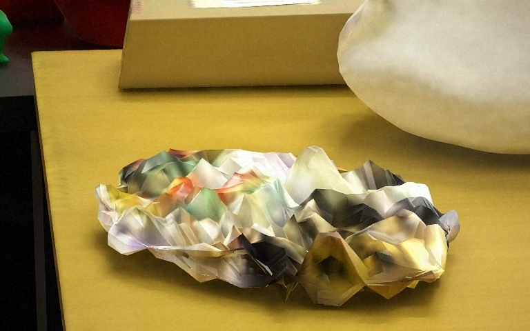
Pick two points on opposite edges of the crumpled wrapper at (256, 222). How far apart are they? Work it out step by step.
Actual size ≈ 14.5 cm
Endpoints: (98, 216), (459, 231)
Apparent size = √((459 − 98)² + (231 − 216)²) = 361 px
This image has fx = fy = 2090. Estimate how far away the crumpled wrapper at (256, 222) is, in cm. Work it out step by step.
Distance = focal length × actual size ÷ apparent size = 2090 × 14.5 ÷ 361 = 83.9 cm
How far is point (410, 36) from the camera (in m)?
0.970
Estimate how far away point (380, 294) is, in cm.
79.1
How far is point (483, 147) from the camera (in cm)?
97.7
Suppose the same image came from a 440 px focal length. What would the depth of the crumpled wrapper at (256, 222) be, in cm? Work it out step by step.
Distance = focal length × actual size ÷ apparent size = 440 × 14.5 ÷ 361 = 17.7 cm
